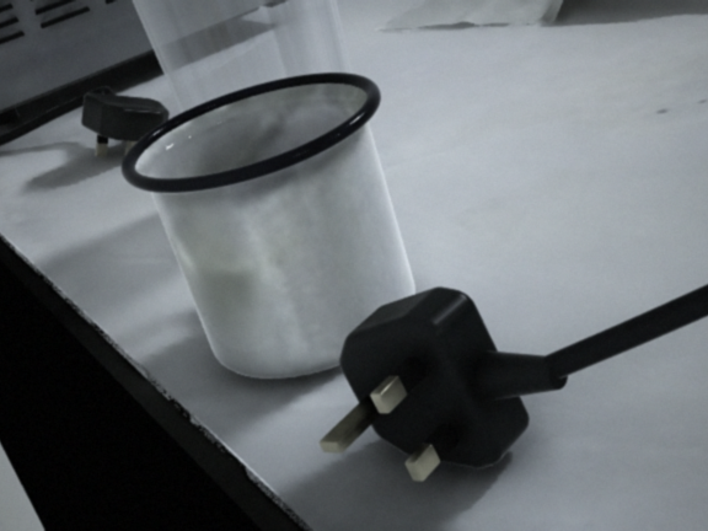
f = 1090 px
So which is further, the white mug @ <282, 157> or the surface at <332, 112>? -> the surface at <332, 112>
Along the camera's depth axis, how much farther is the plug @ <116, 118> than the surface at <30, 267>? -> 10.2 centimeters
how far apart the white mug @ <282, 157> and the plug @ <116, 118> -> 33.9 centimeters
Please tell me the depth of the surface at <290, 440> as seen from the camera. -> 34.7 centimeters
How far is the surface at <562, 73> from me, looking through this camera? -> 58.7 centimeters
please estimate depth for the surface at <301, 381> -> 37.7 centimeters
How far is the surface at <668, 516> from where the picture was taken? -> 27.1 centimeters
